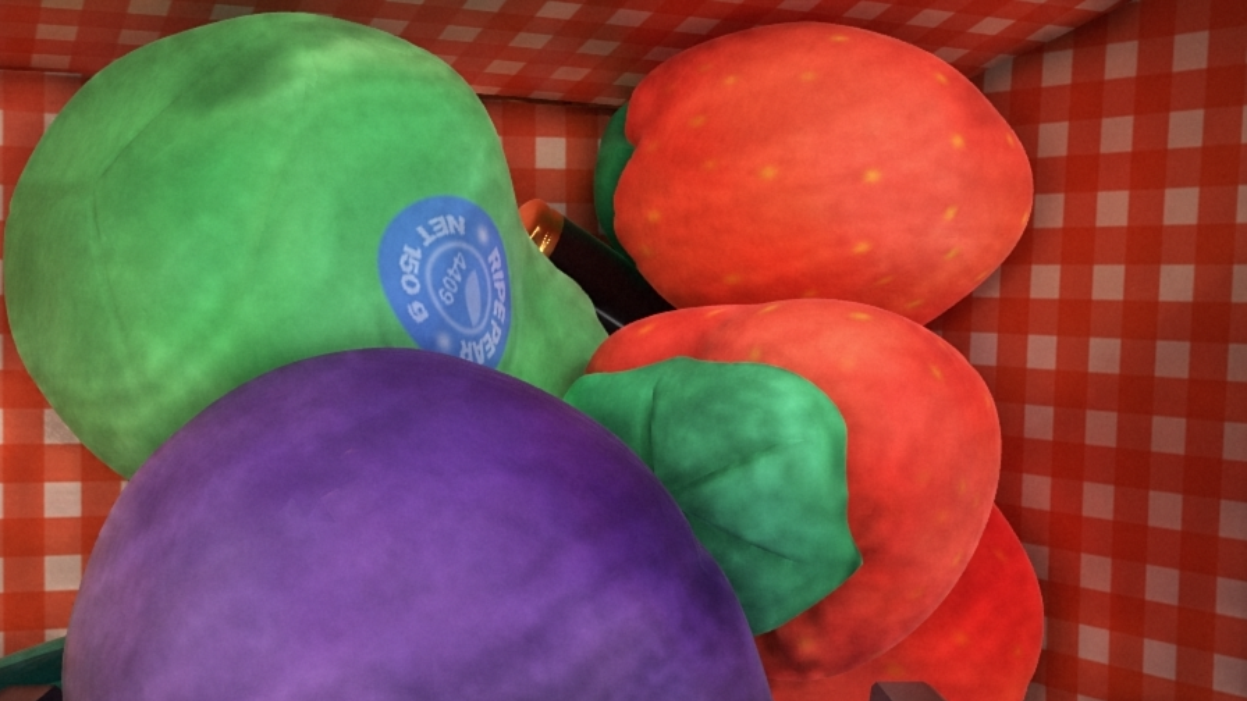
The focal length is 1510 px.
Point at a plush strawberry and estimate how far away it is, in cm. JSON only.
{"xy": [718, 194], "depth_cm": 20.0}
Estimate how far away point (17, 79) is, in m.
0.212
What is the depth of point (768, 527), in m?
0.164
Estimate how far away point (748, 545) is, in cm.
16.7
